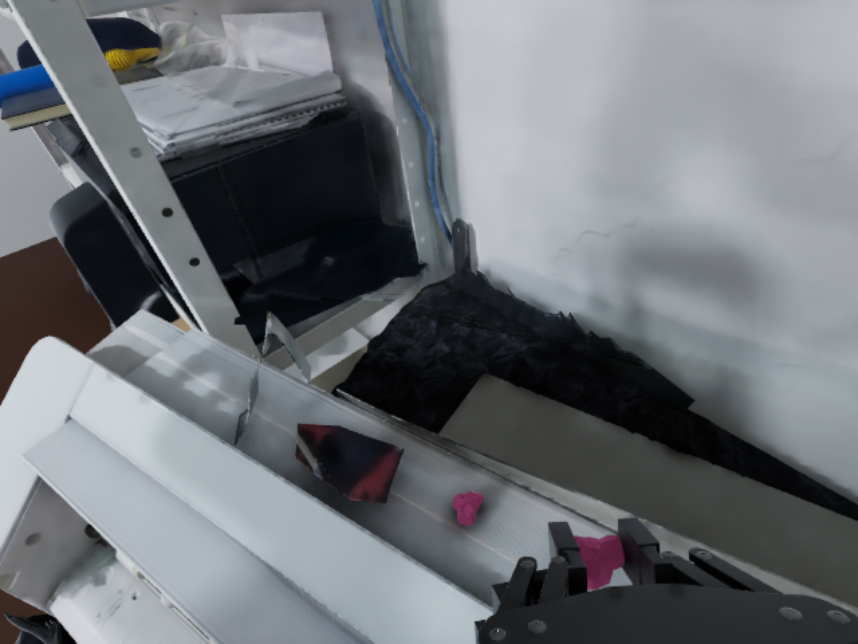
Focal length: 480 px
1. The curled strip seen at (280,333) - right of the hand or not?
No
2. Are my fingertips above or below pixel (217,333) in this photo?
Below
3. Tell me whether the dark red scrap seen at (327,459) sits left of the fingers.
Yes
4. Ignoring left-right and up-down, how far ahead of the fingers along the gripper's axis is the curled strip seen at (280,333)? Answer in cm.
9.2 centimeters
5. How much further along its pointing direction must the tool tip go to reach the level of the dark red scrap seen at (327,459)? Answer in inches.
2.7 inches
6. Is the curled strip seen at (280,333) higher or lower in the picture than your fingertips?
Higher
